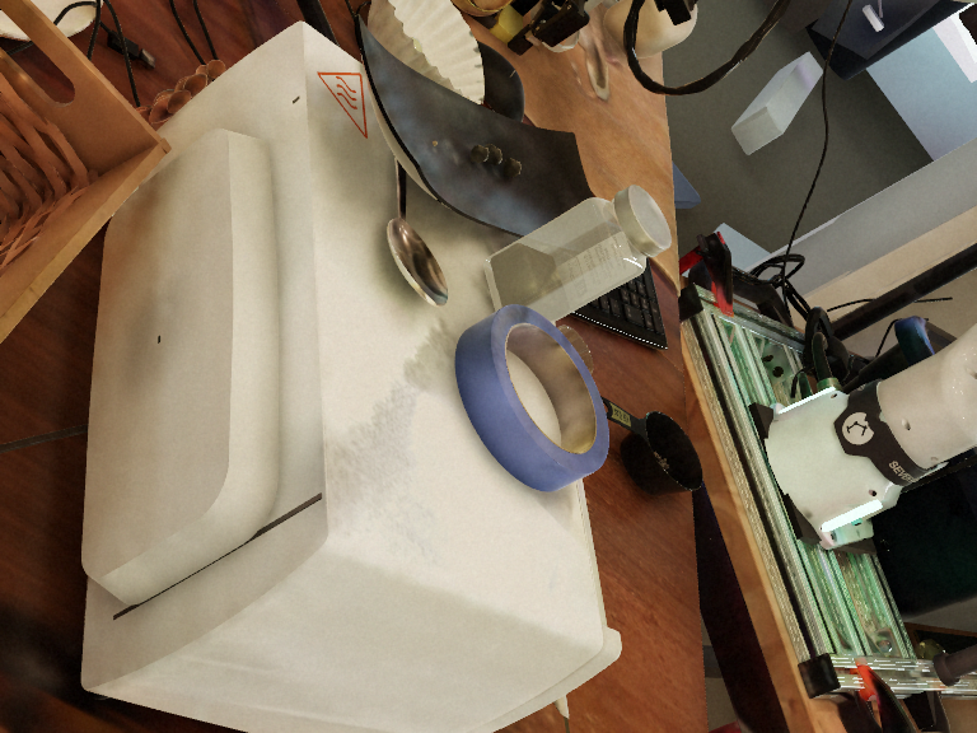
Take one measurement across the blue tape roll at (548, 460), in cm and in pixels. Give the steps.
Physical span ≈ 10.3 cm
Edge pixels: (483, 319), (579, 479)
Span in pixels = √((579 - 483)² + (479 - 319)²) = 187 px
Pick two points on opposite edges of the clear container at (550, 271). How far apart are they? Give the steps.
Physical span ≈ 9.1 cm
Edge pixels: (493, 303), (623, 231)
Span in pixels = √((623 - 493)² + (303 - 231)²) = 149 px
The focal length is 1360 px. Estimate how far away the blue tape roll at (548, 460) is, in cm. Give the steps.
Distance from the camera = focal length · physical span / span in pixels = 1360 · 10.3 / 187 = 74.9 cm
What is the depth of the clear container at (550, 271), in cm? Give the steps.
Distance from the camera = focal length · physical span / span in pixels = 1360 · 9.1 / 149 = 83.1 cm
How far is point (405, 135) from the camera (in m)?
0.761
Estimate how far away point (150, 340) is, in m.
0.723
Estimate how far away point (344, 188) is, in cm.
74.5
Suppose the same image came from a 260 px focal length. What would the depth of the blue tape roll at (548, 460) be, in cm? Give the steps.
Distance from the camera = focal length · physical span / span in pixels = 260 · 10.3 / 187 = 14.3 cm
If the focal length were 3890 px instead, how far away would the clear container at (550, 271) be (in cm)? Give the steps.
Distance from the camera = focal length · physical span / span in pixels = 3890 · 9.1 / 149 = 237.6 cm
